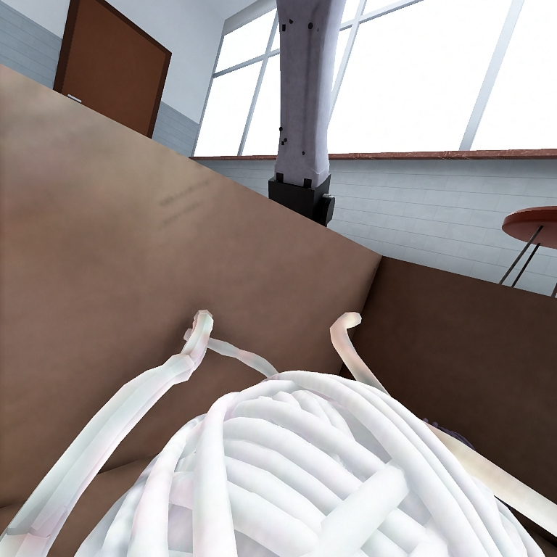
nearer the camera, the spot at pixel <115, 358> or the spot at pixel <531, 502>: the spot at pixel <531, 502>
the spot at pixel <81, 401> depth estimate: 7.7 cm
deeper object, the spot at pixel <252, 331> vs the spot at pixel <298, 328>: the spot at pixel <298, 328>
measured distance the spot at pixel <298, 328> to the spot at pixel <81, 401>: 9.3 cm
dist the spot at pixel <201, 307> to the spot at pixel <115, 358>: 3.0 cm
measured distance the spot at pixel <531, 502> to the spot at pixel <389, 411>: 3.9 cm
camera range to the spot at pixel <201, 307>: 9.6 cm
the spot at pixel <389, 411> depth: 3.9 cm
